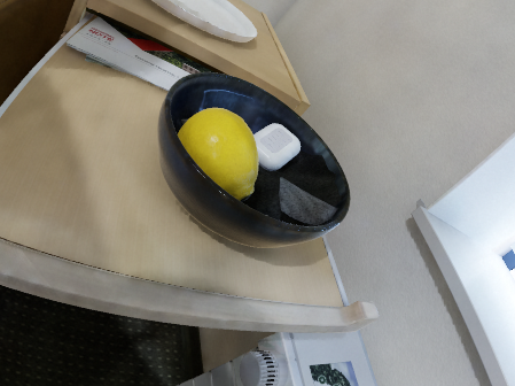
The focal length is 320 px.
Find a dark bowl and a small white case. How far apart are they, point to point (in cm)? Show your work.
Dark bowl: pixel (232, 93), depth ≈ 31.3 cm
Small white case: pixel (275, 143), depth ≈ 31.4 cm
Gap across the image ≈ 7.1 cm
Depth gap = 31.4 - 31.3 = 0.1 cm
Total distance = sqrt(gap across the image^2 + depth gap^2) = sqrt(7.1^2 + 0.1^2) = 7.1 cm
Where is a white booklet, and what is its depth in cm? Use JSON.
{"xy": [129, 56], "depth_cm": 31.1}
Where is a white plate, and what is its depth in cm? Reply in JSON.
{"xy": [204, 12], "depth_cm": 48.0}
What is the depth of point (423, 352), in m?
0.335
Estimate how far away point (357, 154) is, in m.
0.537
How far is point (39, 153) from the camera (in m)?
0.172
